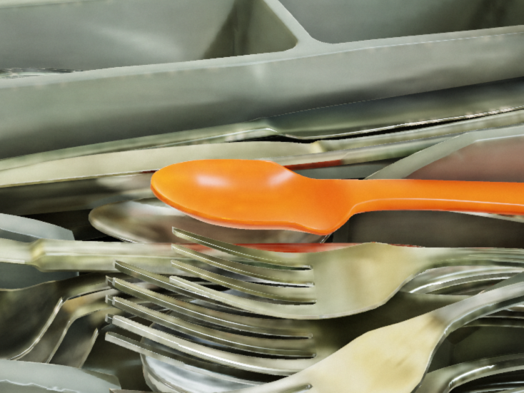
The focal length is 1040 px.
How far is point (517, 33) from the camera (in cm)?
37.7
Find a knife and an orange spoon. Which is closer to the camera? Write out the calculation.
Knife: at (369, 118), depth ≈ 36.0 cm
Orange spoon: at (206, 196), depth ≈ 30.5 cm
Depths: 30.5 < 36.0
Closer: orange spoon
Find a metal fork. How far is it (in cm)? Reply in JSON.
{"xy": [360, 287], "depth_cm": 25.9}
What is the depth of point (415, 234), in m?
0.32
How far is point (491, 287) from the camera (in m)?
0.27
